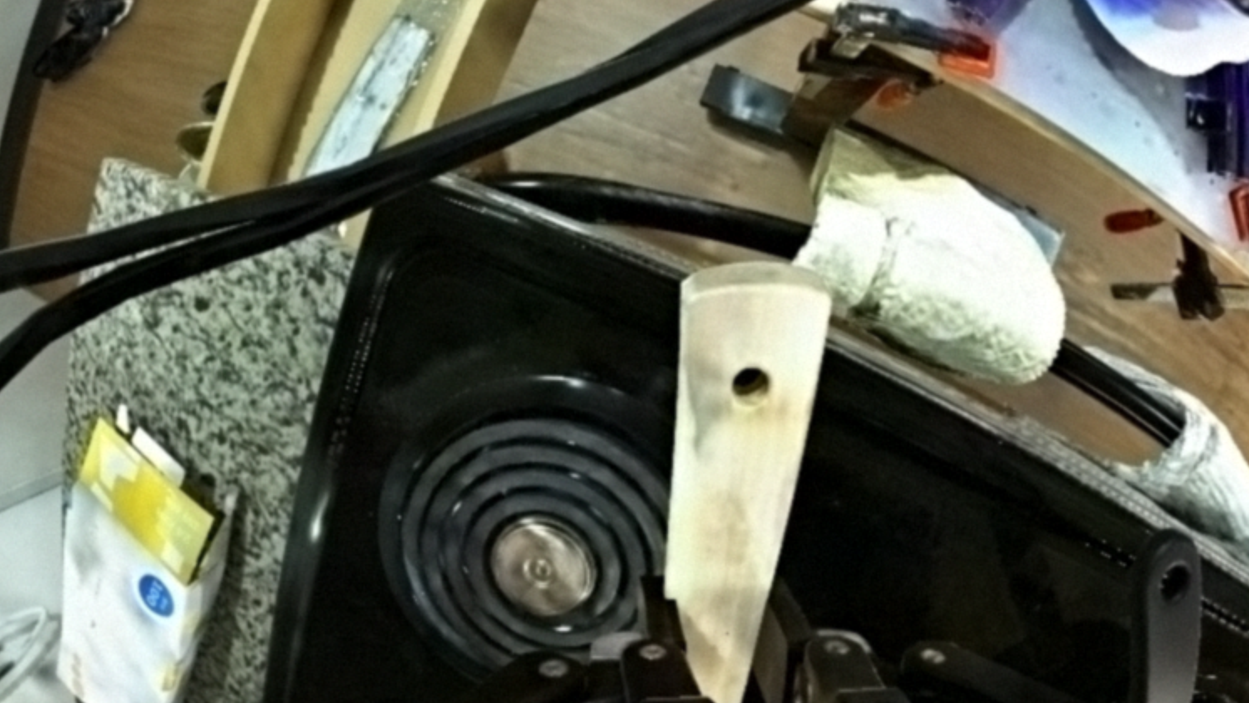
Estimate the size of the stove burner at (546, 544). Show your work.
Real size ≈ 12.1 cm
Edge pixels: (442, 452), (629, 618)
Apparent size = √((629 − 442)² + (618 − 452)²) = 250 px
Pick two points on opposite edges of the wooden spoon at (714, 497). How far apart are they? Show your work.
Real size ≈ 2.5 cm
Edge pixels: (671, 495), (791, 503)
Apparent size = √((791 − 671)² + (503 − 495)²) = 120 px
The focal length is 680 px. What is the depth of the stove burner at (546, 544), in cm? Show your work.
Depth = focal length × real size ÷ apparent size = 680 × 12.1 ÷ 250 = 32.9 cm
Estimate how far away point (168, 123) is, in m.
1.256
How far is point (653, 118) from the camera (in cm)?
111.1
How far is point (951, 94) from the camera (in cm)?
100.7
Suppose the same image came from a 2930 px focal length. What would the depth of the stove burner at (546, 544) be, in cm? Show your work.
Depth = focal length × real size ÷ apparent size = 2930 × 12.1 ÷ 250 = 141.8 cm
